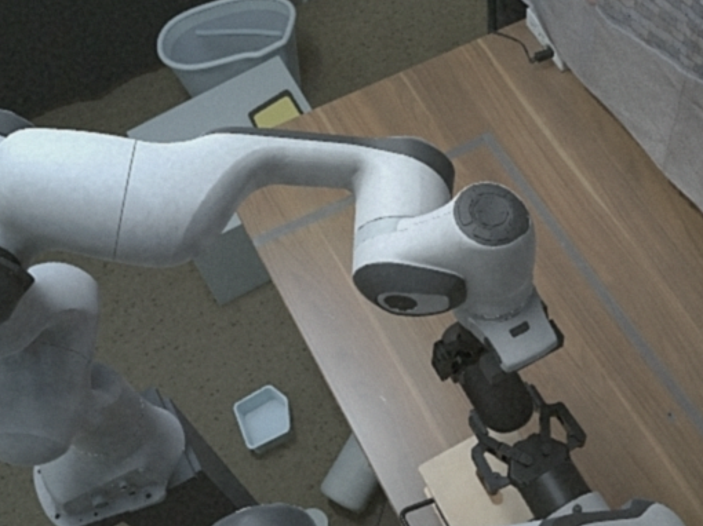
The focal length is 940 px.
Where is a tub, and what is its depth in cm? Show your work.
Pixel: (263, 405)
Edge pixels: (253, 392), (277, 445)
Apparent size = sqrt((277 - 253)^2 + (445 - 392)^2) = 58 px
Real size ≈ 14.6 cm
Distance from the camera = focal length * real size / apparent size = 940 * 14.6 / 58 = 236.6 cm
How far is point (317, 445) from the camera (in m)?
2.370
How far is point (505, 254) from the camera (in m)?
0.864
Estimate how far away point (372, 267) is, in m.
0.887
